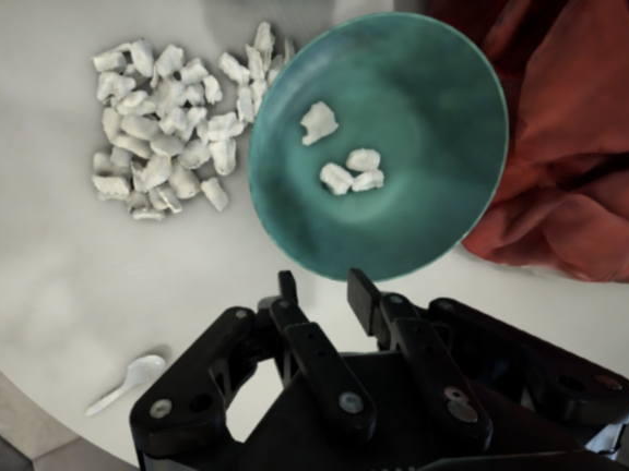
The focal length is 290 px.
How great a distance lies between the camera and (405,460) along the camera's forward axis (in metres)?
0.066

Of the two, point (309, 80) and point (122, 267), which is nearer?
point (309, 80)

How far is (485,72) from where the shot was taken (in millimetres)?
192

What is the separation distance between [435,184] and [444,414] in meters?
0.215

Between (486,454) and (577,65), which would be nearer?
(486,454)

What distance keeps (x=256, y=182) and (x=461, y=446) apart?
6.84 inches

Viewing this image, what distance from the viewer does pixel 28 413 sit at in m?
0.636

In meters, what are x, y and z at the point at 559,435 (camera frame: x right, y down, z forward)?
(0.056, 0.047, 0.077)

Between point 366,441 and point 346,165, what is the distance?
0.217 meters

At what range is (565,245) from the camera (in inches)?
9.70

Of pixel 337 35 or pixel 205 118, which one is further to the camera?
pixel 205 118

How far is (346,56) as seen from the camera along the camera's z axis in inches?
8.17

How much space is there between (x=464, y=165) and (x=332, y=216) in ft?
0.354

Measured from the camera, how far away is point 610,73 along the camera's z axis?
0.206 m

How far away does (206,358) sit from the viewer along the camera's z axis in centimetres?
8.7

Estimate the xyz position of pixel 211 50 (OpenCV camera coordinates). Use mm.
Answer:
(-82, -143, 214)

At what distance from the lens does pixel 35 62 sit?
194 millimetres
